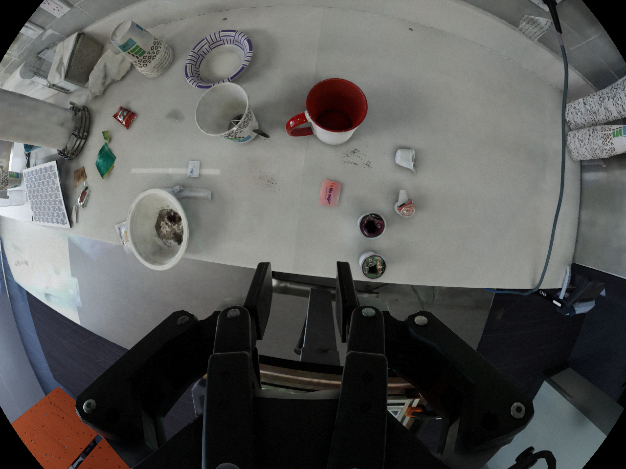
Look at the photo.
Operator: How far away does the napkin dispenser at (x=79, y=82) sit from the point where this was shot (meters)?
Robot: 0.370
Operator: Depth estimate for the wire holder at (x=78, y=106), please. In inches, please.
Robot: 15.0
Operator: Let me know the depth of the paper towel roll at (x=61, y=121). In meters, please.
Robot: 0.338
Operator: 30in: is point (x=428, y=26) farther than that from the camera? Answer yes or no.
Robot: no
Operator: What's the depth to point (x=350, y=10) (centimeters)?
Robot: 38.4
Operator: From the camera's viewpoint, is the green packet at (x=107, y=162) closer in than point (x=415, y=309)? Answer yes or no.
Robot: yes
